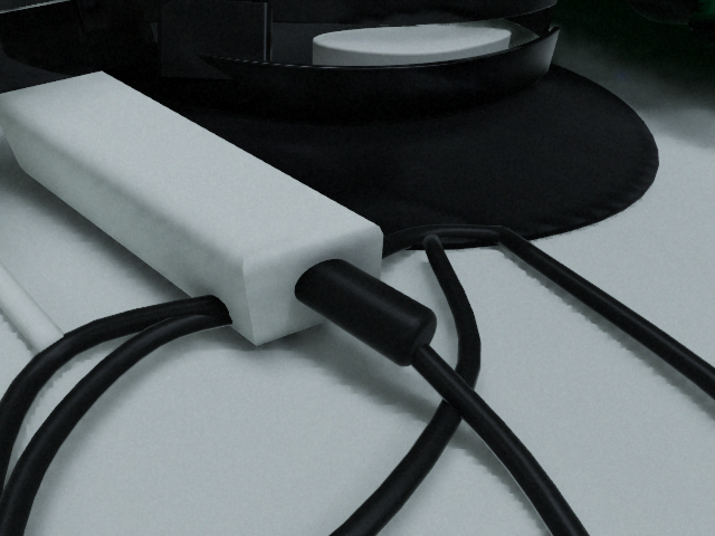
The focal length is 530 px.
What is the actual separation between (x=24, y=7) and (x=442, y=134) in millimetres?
131

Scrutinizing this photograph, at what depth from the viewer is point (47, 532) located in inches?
3.25

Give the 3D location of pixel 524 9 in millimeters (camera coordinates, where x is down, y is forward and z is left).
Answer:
(-108, 223, -70)

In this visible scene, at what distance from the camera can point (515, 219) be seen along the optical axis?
154 mm

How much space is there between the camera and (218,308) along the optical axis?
0.109 m

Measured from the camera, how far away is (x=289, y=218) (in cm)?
10.3

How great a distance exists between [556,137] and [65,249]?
6.60 inches

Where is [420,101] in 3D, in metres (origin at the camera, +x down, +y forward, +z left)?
(-0.062, 0.198, -0.024)

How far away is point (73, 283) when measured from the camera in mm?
126

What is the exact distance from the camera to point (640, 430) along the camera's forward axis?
0.340 ft

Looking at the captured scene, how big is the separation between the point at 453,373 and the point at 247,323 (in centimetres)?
4.2

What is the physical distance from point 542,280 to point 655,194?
0.225 feet

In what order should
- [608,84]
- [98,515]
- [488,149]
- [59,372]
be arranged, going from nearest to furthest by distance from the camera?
1. [98,515]
2. [59,372]
3. [488,149]
4. [608,84]

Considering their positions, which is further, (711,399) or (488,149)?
(488,149)

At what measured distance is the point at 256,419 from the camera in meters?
0.100

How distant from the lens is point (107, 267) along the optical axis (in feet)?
0.432

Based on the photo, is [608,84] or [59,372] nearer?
[59,372]
